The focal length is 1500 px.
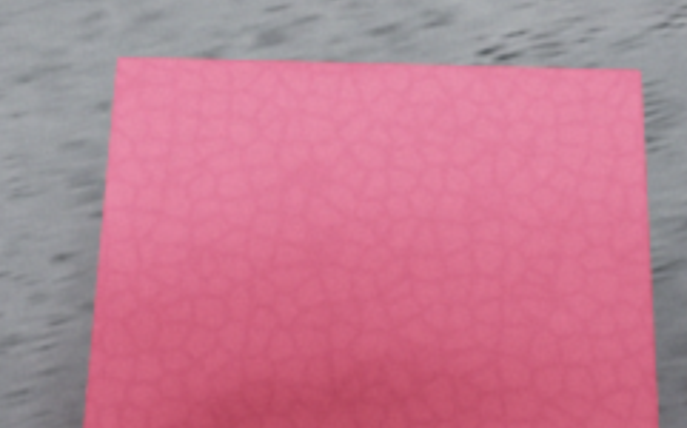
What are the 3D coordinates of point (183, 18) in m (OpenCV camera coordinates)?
(-0.025, -0.031, 0.238)

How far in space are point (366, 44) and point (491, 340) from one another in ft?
0.297

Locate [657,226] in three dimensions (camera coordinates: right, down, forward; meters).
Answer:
(0.047, 0.002, 0.225)

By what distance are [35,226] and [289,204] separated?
7.5cm

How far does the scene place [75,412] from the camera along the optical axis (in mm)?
214

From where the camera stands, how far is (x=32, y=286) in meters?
0.221

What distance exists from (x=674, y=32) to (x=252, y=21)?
67mm

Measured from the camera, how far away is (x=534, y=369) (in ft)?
0.508

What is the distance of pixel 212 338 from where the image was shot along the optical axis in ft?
0.511

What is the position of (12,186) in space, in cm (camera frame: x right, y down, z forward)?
(-5.0, -0.4, 22.7)

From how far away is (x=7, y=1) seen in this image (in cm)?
23.9

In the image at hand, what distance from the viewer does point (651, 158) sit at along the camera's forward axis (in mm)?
229

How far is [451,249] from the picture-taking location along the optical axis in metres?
0.160

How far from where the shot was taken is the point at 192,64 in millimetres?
168

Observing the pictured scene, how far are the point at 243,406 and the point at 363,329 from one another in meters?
0.015

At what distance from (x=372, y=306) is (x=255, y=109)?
1.03 inches

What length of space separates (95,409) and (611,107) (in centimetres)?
6.5

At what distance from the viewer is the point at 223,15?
23.8 cm
